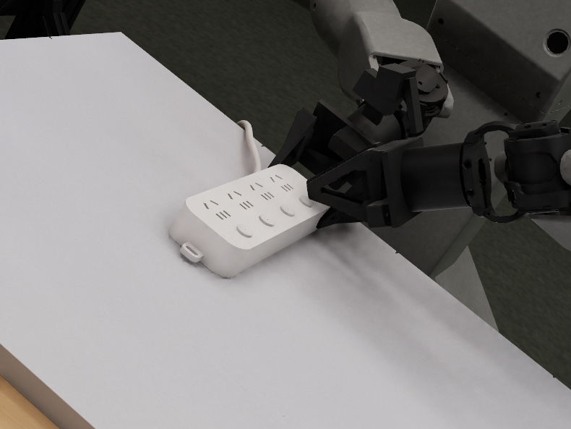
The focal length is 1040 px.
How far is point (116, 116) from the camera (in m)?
0.96
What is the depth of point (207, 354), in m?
0.73
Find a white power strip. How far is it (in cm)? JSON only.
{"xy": [202, 231], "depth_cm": 82.3}
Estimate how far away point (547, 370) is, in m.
2.69
